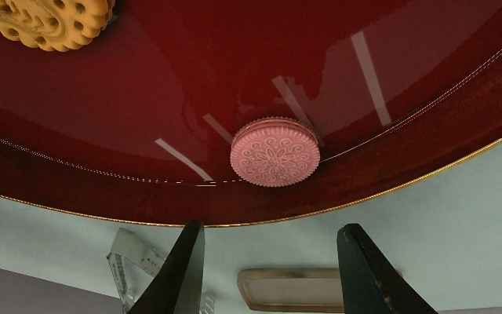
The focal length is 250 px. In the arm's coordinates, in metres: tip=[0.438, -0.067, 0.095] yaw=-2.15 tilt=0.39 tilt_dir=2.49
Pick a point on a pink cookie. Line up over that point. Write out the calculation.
Pink cookie: pixel (254, 152)
Going straight down, the gripper lands at: (269, 169)
Error right in the picture ≈ -0.008 m
Error up in the picture ≈ 0.013 m
Picture right, in the arm's axes = (cos(yaw), sin(yaw)) = (cos(-2.15), sin(-2.15)) = (-0.547, -0.837)
Picture up, in the arm's axes = (-sin(yaw), cos(yaw)) = (0.837, -0.547)
Move = error right × picture right + error up × picture up = -0.008 × (-0.547, -0.837) + 0.013 × (0.837, -0.547) = (0.015, 0.000) m
Target = tip + move = (0.438, -0.067) + (0.015, 0.000) = (0.453, -0.067) m
Distance to move = √(0.015² + 0.000²) = 0.015 m
Lined up to begin with (within 0.02 m)? 0.015 < 0.02, so yes
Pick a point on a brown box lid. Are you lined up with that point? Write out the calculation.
Brown box lid: pixel (253, 282)
Going straight down, the gripper lands at: (269, 169)
Error right in the picture ≈ -0.006 m
Error up in the picture ≈ -0.255 m
Picture right, in the arm's axes = (cos(yaw), sin(yaw)) = (cos(-2.15), sin(-2.15)) = (-0.547, -0.837)
Picture up, in the arm's axes = (-sin(yaw), cos(yaw)) = (0.837, -0.547)
Move = error right × picture right + error up × picture up = -0.006 × (-0.547, -0.837) + (-0.255) × (0.837, -0.547) = (-0.210, 0.145) m
Target = tip + move = (0.438, -0.067) + (-0.210, 0.145) = (0.228, 0.078) m
Distance to move = √((-0.210)² + 0.145²) = 0.255 m
Lined up (within 0.02 m)? 0.255 ≥ 0.02, so no
